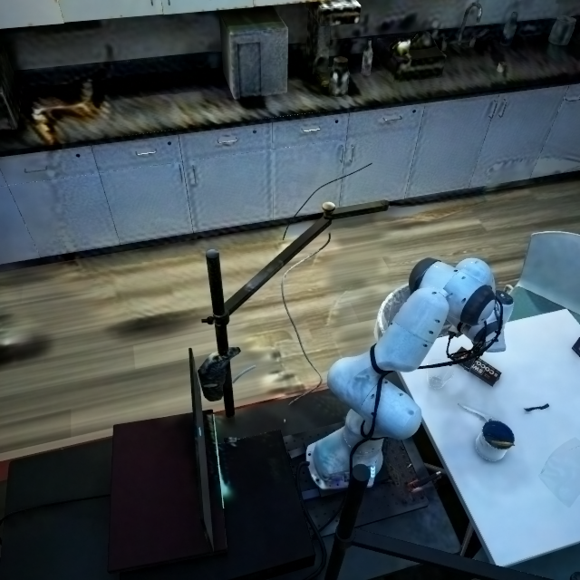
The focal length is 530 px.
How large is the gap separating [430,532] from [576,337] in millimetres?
1003

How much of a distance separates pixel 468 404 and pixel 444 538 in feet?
1.59

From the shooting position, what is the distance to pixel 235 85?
9.321 ft

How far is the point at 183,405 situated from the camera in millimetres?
2564

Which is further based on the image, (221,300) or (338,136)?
(338,136)

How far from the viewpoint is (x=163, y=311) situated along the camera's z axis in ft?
9.72

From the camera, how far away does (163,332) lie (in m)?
2.86

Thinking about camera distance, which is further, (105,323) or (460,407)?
(105,323)

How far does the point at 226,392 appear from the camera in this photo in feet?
5.15

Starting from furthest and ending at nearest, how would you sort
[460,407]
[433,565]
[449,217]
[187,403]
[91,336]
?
[449,217] > [91,336] > [187,403] > [460,407] > [433,565]

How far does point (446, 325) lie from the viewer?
2345 mm

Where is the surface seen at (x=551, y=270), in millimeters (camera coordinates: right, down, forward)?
(1194, -89, 2414)

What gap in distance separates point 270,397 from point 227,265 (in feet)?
3.13

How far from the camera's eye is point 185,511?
137.2 centimetres

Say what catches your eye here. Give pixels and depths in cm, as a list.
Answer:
- white cup (485, 449): 162.7 cm
- brown candy box (490, 376): 184.4 cm
- laptop (179, 507): 138.0 cm

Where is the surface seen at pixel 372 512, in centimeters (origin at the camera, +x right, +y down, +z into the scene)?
(22.9, 62.2, 147.7)

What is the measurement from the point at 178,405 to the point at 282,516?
4.208 feet

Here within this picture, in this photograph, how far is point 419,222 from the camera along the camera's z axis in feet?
11.55
